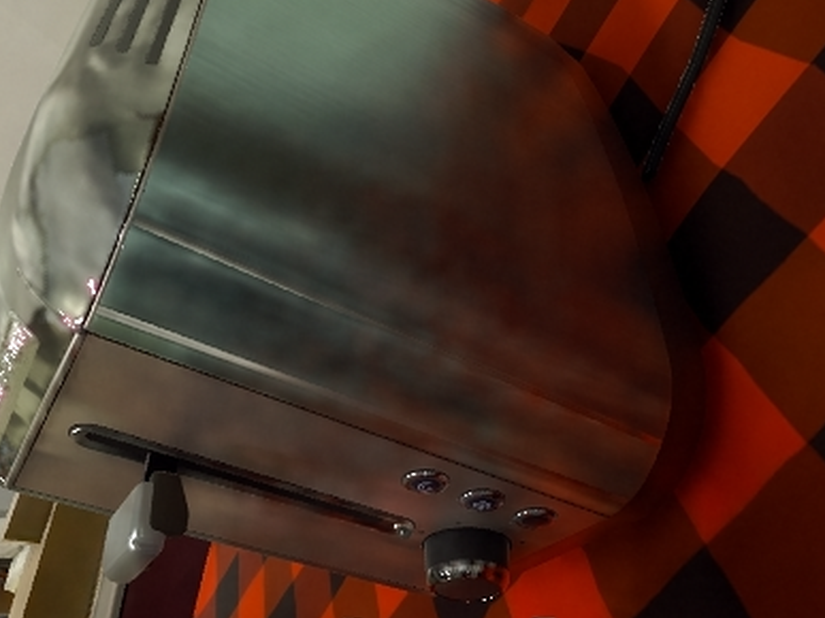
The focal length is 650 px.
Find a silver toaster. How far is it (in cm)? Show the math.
Position in the image: (448, 222)
Opposite edges: (27, 125), (658, 507)
Size in pixels = sqrt((658 - 27)^2 + (507 - 125)^2) = 738 px
Real size ≈ 17.7 cm
Distance = focal length * real size / size in pixels = 650 * 17.7 / 738 = 15.6 cm
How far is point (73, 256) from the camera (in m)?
0.12
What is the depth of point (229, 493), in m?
0.18
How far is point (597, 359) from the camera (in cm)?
16.8
